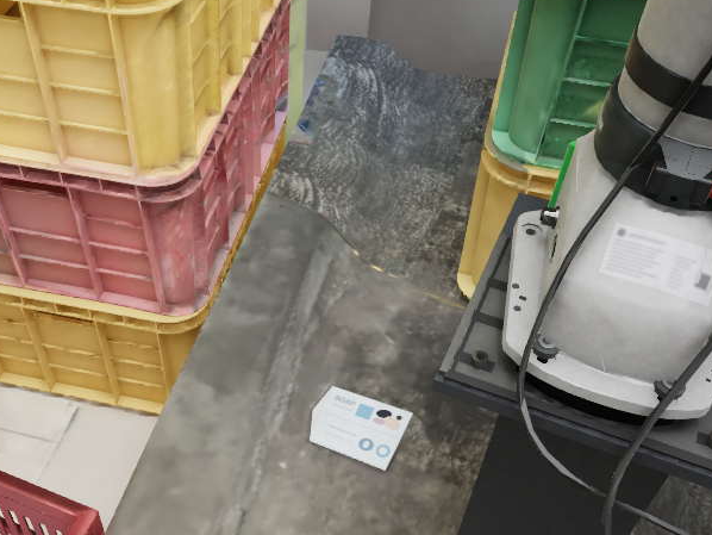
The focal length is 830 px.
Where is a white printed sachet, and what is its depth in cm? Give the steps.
Location: (364, 417)
Edge pixels: (313, 409), (398, 441)
Size in the image = sqrt((398 - 313)^2 + (441 - 409)^2) = 91 px
Real size: about 11.9 cm
Depth = focal length * real size / size in the image = 830 * 11.9 / 91 = 108.5 cm
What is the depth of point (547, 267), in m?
0.611
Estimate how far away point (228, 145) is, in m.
1.239
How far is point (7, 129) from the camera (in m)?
1.058
